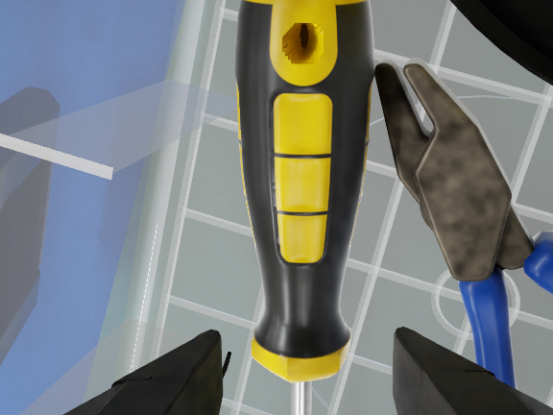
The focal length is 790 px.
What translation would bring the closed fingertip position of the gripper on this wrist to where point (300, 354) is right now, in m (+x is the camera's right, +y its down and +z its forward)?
(-0.001, -0.001, 0.010)

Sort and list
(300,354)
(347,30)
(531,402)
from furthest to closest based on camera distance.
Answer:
(300,354) → (347,30) → (531,402)

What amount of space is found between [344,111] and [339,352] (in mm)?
54

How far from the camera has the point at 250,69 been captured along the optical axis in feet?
0.481

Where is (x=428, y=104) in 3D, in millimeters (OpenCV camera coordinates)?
(29, -20, 153)

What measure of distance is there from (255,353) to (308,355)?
0.53 inches

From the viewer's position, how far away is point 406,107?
157mm

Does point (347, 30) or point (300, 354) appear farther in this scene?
point (300, 354)

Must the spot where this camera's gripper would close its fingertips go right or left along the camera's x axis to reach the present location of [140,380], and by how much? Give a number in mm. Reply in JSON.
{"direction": "left", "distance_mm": 28}

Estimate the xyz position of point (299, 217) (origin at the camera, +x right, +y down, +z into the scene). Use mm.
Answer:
(4, 2, 155)

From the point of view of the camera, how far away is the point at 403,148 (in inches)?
6.28

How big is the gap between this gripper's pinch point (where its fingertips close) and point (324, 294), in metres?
0.016

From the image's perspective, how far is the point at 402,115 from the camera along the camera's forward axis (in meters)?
0.157

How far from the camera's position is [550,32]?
79 millimetres

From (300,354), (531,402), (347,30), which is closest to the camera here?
(531,402)

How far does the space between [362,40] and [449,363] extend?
6.0 cm

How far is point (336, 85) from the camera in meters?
0.144

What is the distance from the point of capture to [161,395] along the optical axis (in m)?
0.121

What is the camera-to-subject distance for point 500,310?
0.164 m

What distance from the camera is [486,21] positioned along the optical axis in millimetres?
79

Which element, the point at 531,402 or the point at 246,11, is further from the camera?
the point at 246,11

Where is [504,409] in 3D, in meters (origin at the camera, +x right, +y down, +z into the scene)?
(0.033, 0.029, 0.113)

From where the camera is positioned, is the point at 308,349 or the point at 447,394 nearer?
the point at 447,394
